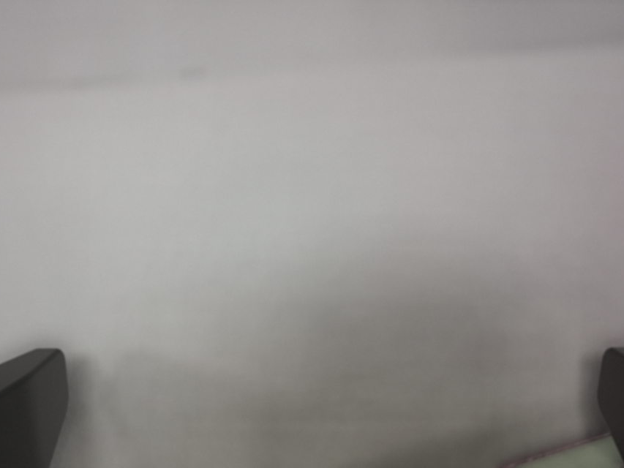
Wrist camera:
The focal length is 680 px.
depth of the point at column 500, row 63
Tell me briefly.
126mm or so.

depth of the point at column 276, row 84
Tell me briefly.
124mm or so.

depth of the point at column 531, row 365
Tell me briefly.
122mm or so.

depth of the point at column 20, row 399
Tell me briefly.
90mm or so.

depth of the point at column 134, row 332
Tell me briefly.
119mm or so.

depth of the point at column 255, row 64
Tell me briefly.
124mm or so.

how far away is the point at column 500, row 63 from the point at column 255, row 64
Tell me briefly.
Straight line: 44mm.

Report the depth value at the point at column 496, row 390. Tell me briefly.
About 121mm from the camera.

